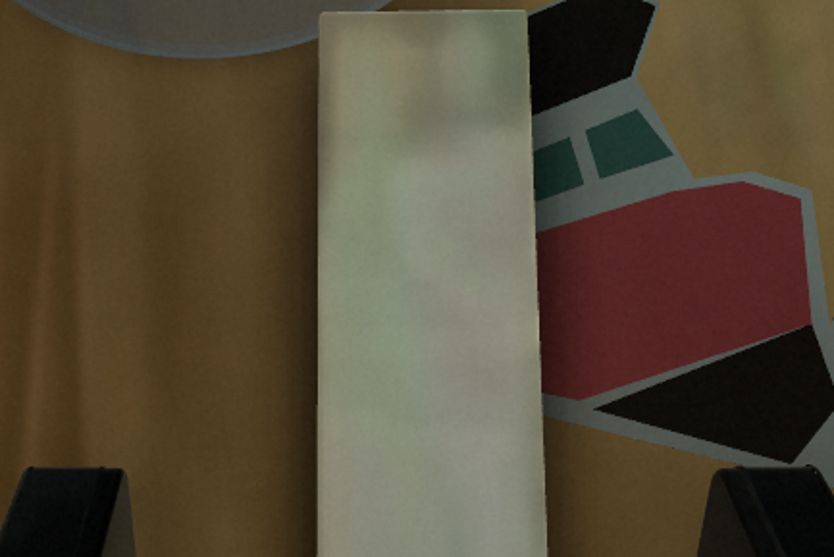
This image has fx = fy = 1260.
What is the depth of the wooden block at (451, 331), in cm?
14.3
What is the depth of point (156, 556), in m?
0.15
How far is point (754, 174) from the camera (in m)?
0.16
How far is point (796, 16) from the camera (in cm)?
16.7
